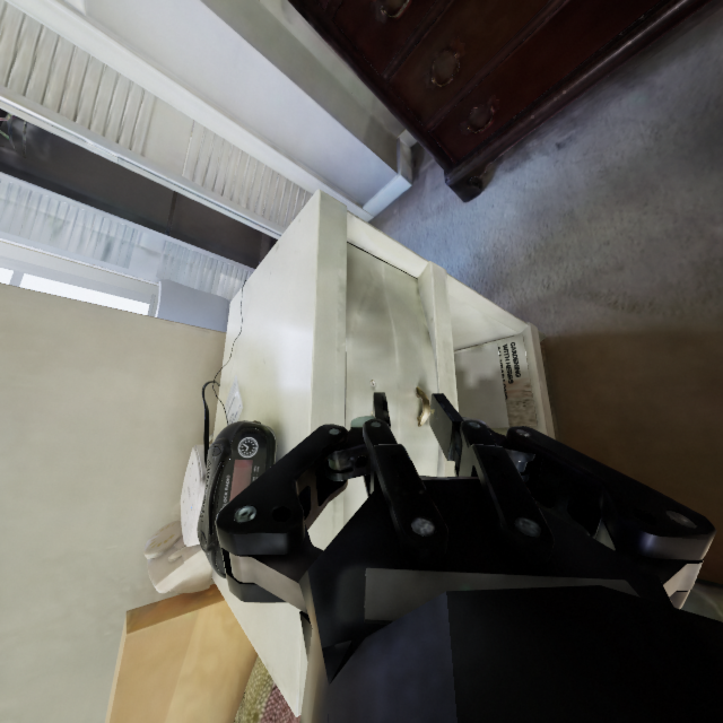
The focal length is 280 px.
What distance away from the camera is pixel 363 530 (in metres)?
0.074

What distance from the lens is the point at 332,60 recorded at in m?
1.001

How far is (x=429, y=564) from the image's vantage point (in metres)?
0.065

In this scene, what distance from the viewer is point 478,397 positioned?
711mm

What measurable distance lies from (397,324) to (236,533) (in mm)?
313

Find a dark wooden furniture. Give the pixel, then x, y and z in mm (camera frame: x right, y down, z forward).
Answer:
(542, 49), at (399, -687, 611)

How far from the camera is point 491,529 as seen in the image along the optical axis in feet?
0.244

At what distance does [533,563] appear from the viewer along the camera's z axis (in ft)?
0.211

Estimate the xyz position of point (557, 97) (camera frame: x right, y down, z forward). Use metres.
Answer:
(0.483, -0.650, 0.685)

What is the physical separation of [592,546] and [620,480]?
0.033 m

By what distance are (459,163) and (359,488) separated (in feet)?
3.301

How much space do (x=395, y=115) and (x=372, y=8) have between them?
0.208 meters

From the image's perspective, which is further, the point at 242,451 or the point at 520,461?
the point at 242,451

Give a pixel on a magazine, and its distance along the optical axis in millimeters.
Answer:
(520, 390), 639 millimeters

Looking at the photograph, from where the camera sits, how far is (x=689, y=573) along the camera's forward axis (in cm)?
7.3

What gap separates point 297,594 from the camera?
69mm

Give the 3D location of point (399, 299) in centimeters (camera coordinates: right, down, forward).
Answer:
(5.3, -8.6, 38.6)

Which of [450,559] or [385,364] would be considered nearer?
[450,559]

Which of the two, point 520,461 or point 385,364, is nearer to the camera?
point 520,461
